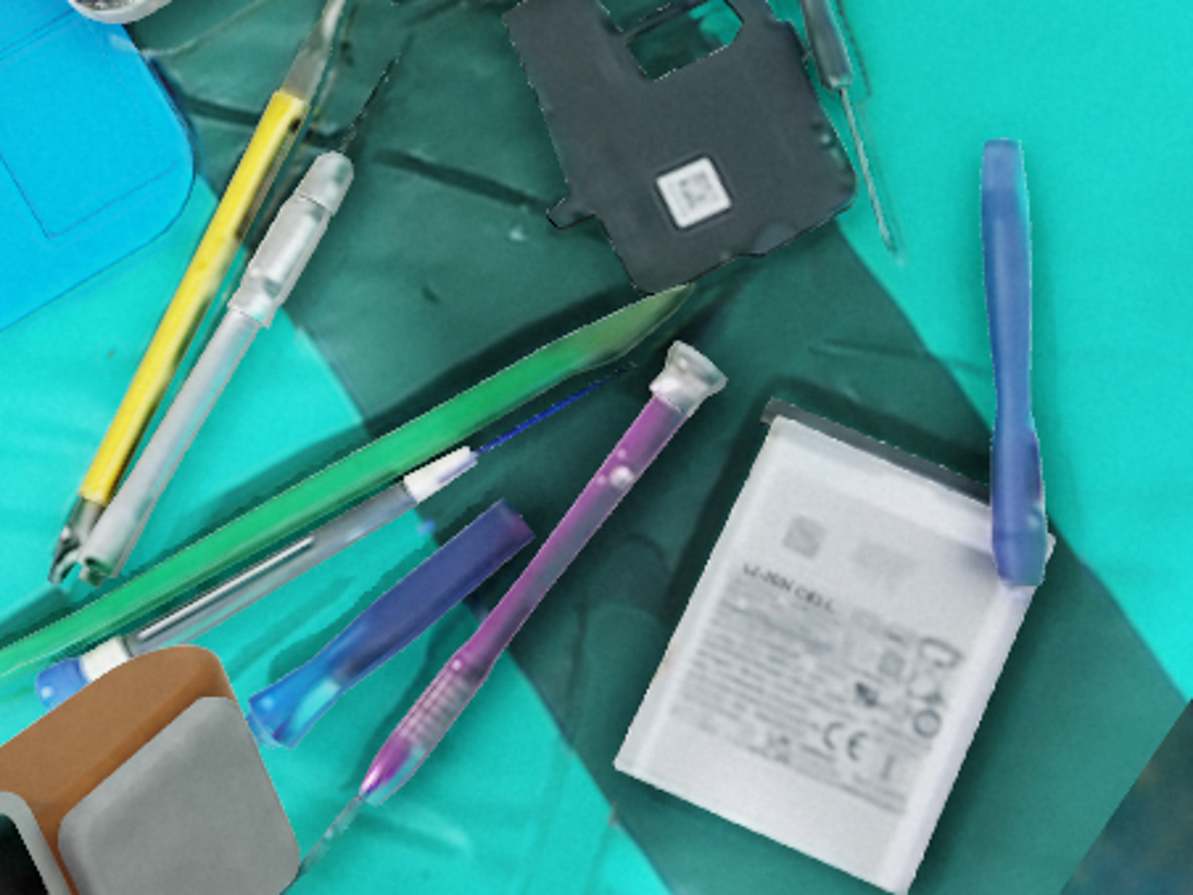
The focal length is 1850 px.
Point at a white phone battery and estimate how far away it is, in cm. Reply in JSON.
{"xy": [848, 587], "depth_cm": 31.5}
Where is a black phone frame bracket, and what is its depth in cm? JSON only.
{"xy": [735, 159], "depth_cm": 33.2}
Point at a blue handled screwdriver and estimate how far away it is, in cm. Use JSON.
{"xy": [370, 648], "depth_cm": 31.1}
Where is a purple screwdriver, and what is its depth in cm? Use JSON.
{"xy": [389, 774], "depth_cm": 31.0}
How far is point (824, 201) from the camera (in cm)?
33.0
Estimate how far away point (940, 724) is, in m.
0.311
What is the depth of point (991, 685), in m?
0.312
